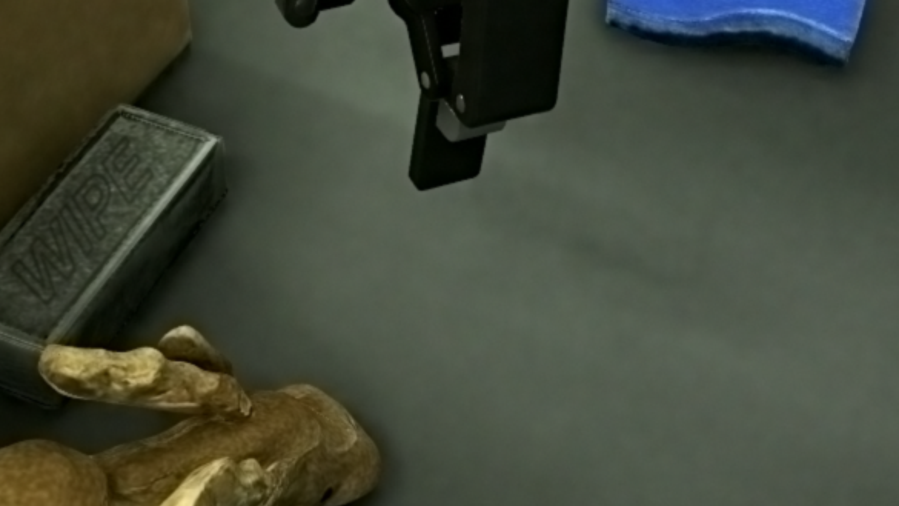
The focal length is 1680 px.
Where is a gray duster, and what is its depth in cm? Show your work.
Location: (34, 276)
Opposite edges: (24, 206), (146, 299)
Size in pixels = √((146 - 24)² + (299 - 206)²) = 153 px
Actual size ≈ 5.8 cm
Depth = focal length · actual size / size in pixels = 1680 · 5.8 / 153 = 63.7 cm
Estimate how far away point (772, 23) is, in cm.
75.3
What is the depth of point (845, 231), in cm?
68.0
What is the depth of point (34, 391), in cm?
59.3
